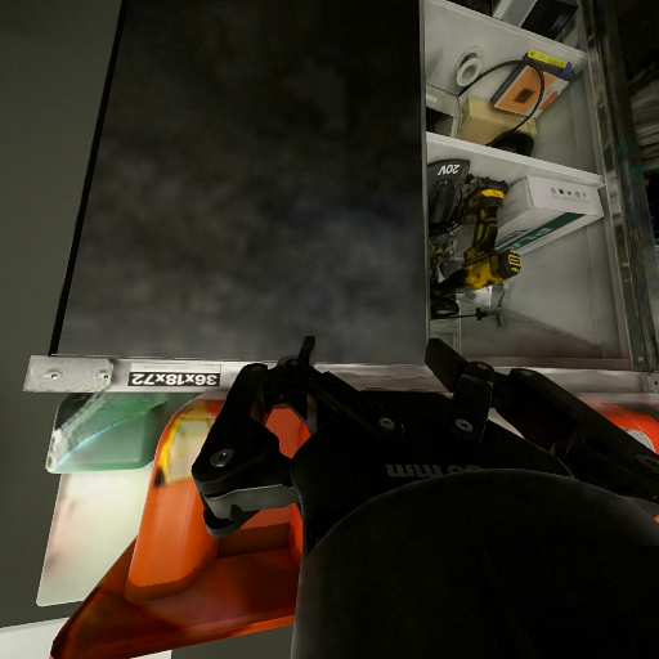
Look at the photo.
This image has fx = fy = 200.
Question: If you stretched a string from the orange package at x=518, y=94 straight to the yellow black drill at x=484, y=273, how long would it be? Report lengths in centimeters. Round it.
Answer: roughly 51 cm

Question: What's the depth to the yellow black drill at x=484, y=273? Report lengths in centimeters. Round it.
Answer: roughly 41 cm

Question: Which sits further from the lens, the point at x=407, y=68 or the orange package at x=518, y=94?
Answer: the orange package at x=518, y=94

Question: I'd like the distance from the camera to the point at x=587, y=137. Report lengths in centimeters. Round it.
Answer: roughly 47 cm

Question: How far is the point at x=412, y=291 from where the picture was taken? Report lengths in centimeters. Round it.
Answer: roughly 27 cm

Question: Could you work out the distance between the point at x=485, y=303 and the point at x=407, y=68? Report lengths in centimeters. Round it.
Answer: roughly 59 cm

